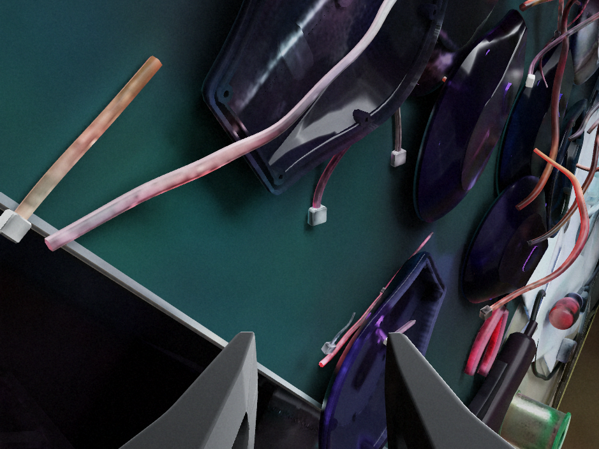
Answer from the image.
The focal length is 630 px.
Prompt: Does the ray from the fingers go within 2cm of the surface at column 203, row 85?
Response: No

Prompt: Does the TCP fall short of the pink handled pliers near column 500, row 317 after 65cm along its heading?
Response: No

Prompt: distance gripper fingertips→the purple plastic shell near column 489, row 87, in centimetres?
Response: 21.5

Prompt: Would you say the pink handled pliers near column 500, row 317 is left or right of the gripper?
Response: right

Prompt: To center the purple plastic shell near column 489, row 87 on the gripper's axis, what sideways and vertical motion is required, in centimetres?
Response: right 7.9 and down 1.3

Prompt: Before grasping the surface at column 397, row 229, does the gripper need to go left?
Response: No

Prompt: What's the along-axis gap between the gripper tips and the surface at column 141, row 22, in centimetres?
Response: 6.8

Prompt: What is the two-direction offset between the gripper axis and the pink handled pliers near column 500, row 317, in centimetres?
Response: right 13.7 and down 23.1

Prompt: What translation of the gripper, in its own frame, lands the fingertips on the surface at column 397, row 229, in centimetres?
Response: right 3.7, down 8.1 and forward 17.9

